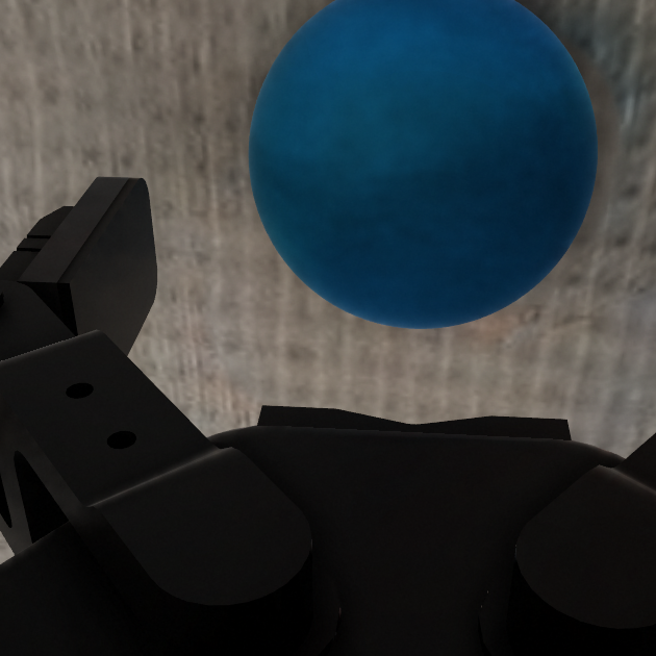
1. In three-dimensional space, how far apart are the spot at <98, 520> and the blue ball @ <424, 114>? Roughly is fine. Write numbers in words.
Nine centimetres.
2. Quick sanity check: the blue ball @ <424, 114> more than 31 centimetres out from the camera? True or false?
False.
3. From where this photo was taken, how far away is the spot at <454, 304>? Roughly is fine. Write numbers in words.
Sixteen centimetres.
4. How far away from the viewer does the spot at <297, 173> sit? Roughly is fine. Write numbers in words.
Sixteen centimetres.
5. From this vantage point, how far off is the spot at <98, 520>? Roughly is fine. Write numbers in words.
Seven centimetres.
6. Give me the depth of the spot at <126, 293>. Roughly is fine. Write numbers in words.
Fourteen centimetres.
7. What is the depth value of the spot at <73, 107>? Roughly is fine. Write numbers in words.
Twenty-one centimetres.
